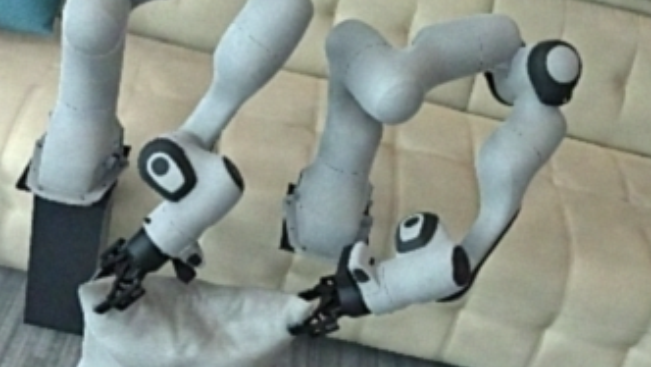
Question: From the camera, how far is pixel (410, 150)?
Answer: approx. 7.0 ft

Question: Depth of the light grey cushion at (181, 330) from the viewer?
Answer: approx. 5.3 ft

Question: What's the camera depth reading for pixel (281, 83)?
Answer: approx. 7.4 ft

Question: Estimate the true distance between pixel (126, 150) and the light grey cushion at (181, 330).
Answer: approx. 1.3 ft

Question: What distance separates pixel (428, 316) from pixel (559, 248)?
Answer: approx. 1.1 ft

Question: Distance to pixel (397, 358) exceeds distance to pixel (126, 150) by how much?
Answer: approx. 1.1 ft

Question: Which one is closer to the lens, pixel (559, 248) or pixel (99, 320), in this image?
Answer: pixel (99, 320)

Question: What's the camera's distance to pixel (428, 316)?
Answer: approx. 6.5 ft

